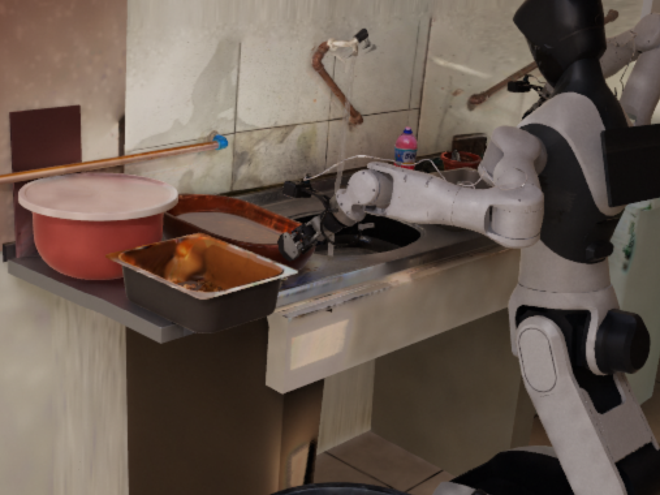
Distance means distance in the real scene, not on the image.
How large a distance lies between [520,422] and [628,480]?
0.801 meters

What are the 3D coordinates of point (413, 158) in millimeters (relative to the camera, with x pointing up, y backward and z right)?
(257, -3204, 240)

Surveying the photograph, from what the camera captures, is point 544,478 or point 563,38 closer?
point 563,38

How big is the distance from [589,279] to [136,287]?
42.00 inches

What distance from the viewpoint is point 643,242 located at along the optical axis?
3.759 m

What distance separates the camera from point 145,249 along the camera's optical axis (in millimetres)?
2393

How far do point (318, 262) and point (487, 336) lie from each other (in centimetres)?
86.8

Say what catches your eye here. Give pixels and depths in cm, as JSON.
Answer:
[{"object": "dirty rectangular pan", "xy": [231, 276], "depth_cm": 243.6}, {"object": "basin lid", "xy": [61, 201], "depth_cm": 239.1}, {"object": "dark maroon tile", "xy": [31, 134], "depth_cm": 252.9}, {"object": "brown pipe", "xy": [211, 143], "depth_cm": 287.8}]

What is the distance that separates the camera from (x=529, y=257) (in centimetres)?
266.7

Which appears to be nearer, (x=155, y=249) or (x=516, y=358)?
(x=155, y=249)

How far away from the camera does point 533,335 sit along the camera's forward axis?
105.18 inches

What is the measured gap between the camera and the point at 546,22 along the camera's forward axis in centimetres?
258.1

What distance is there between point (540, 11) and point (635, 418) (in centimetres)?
101.3

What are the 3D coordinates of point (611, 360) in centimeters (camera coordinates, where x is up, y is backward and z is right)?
(-26.4, -260.7, 65.9)

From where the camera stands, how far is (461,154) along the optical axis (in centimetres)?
348.4

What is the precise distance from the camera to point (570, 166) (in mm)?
2517

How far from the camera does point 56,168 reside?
256.3 centimetres
